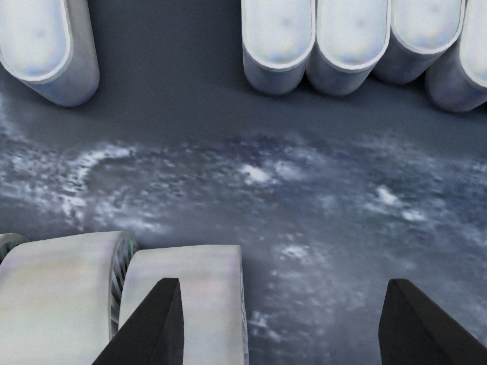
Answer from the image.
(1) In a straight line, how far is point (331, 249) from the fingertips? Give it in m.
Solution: 0.11 metres, roughly.
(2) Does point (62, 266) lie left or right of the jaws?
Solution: Left.
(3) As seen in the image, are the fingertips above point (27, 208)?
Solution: No.
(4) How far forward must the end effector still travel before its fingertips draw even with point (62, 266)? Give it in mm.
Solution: 43 millimetres or so.
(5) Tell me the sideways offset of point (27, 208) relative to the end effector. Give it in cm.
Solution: Estimate: 9 centimetres to the left.
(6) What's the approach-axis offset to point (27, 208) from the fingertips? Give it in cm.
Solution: 10 centimetres in the pointing direction.
